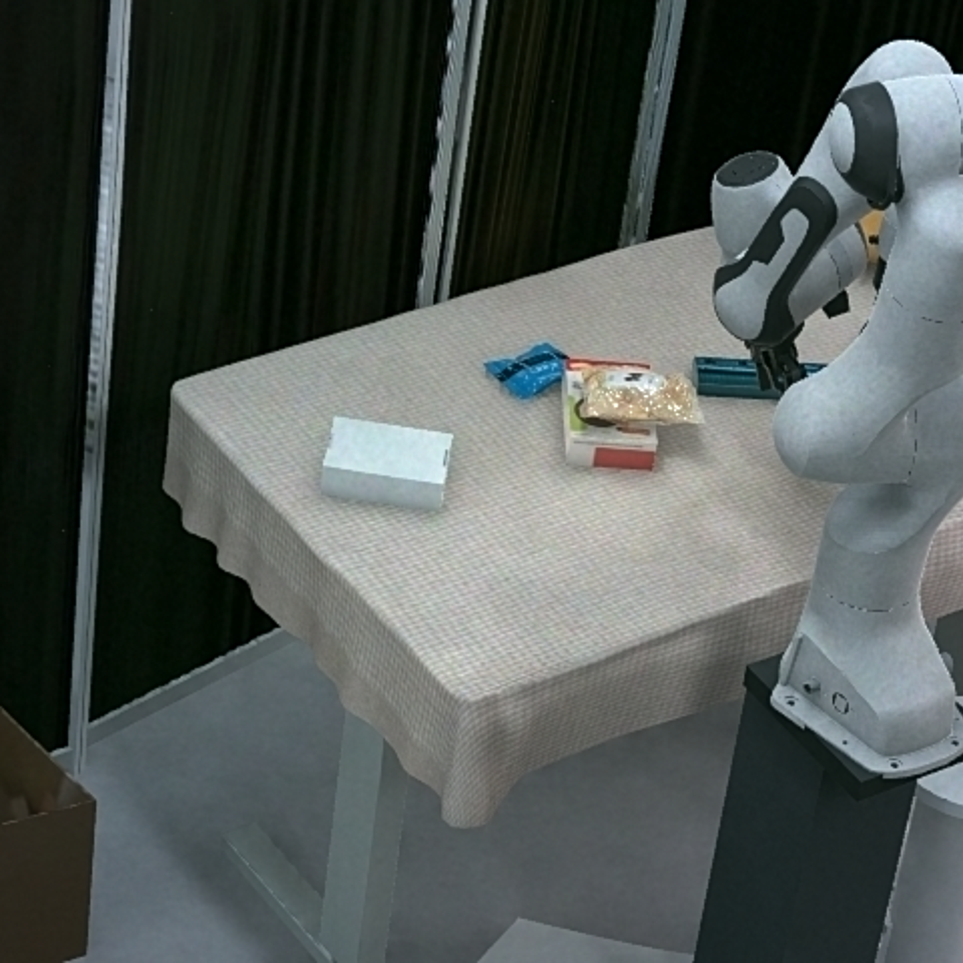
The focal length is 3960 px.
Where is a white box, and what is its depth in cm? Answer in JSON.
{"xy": [396, 462], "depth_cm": 432.0}
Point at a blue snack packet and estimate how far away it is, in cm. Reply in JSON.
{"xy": [548, 370], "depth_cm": 453.2}
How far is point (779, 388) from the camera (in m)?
4.315
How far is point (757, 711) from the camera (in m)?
4.183
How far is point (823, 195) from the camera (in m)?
3.943
